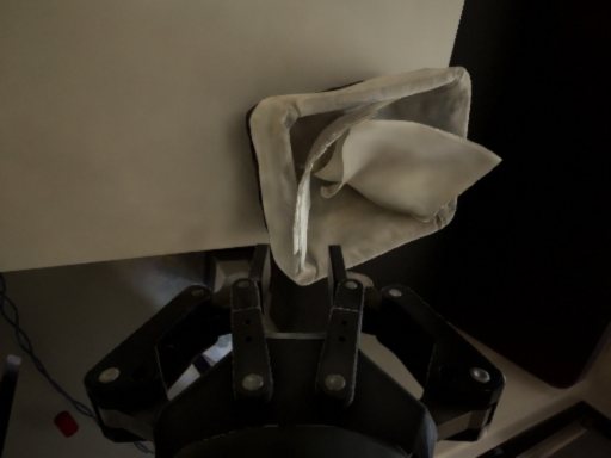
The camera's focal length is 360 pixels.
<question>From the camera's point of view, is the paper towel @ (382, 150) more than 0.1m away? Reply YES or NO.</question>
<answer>YES</answer>
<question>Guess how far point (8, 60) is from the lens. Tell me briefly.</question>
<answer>The camera sees point (8, 60) at a depth of 0.221m.</answer>
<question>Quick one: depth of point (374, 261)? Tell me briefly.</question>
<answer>The camera is separated from point (374, 261) by 0.830m.</answer>
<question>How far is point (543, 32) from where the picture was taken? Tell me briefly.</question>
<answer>Point (543, 32) has a depth from the camera of 0.746m.</answer>
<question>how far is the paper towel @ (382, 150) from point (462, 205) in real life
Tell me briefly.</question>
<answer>Going straight from point (462, 205) to the paper towel @ (382, 150) covers 0.686m.</answer>
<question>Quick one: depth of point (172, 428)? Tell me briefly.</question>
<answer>The camera is separated from point (172, 428) by 0.102m.</answer>
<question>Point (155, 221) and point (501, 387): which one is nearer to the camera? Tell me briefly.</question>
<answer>Depth-wise, of point (155, 221) and point (501, 387), the nearer is point (501, 387).</answer>
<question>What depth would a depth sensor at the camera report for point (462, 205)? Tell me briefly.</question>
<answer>The estimated depth of point (462, 205) from the camera is 0.899m.</answer>
